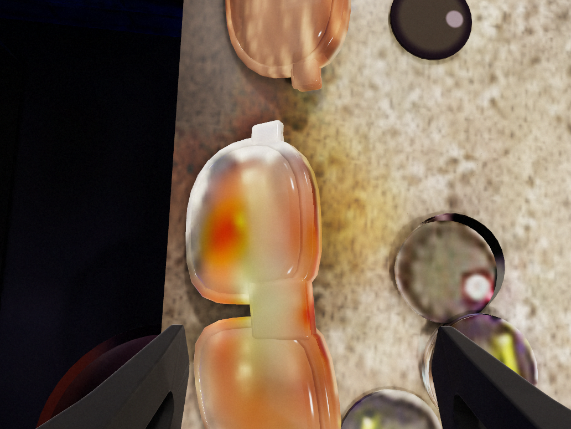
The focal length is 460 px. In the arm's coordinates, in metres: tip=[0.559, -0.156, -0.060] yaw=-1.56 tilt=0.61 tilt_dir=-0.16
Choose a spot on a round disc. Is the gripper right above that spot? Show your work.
Round disc: at (442, 258)
Going straight down, the gripper lands at: (293, 325)
Offset right in the image ≈ 0.057 m
Offset up in the image ≈ 0.020 m
Image right, in the arm's axes = (cos(yaw), sin(yaw)) = (cos(-1.56), sin(-1.56)) = (0.011, -1.000)
Image up, in the arm's axes = (-sin(yaw), cos(yaw)) = (1.000, 0.011)
Move = offset right × image right + offset up × image up = 0.057 × (0.011, -1.000) + 0.020 × (1.000, 0.011) = (0.021, -0.057) m
Target = tip + move = (0.559, -0.156) + (0.021, -0.057) = (0.580, -0.213) m
Distance to move = √(0.021² + (-0.057)²) = 0.061 m
Lined up (within 0.02 m)? 0.061 ≥ 0.02, so no
